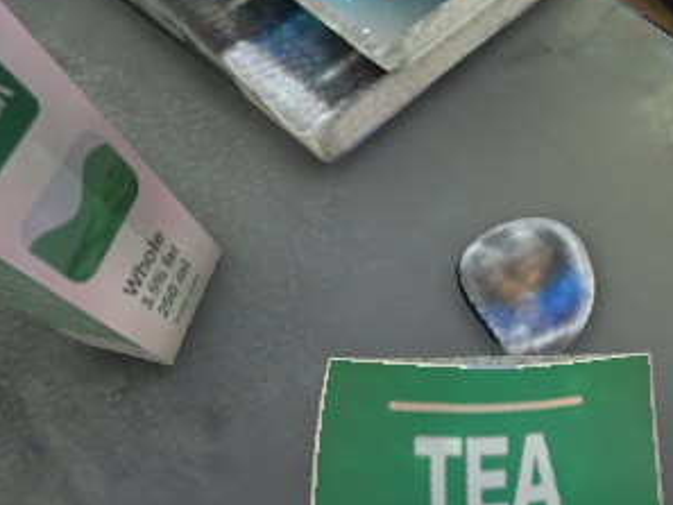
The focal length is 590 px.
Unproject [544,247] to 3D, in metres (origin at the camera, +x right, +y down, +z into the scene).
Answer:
(0.088, -0.002, 0.238)

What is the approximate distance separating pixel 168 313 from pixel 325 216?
0.244 ft

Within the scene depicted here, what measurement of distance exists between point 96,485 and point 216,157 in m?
0.148

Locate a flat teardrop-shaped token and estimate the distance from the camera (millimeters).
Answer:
(520, 275), 235 millimeters

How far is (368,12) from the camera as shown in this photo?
26.6cm

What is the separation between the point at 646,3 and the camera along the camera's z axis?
72.4 cm

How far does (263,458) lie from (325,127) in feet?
0.444

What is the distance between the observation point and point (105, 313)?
0.219 meters

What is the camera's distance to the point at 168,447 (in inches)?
9.27

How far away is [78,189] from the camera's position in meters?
0.205

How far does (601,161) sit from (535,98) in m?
0.047

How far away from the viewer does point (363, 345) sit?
238 mm

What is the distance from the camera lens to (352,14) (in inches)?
10.55

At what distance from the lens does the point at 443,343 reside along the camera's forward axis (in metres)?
0.230

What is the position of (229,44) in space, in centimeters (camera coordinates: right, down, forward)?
(-3.7, -8.5, 29.9)
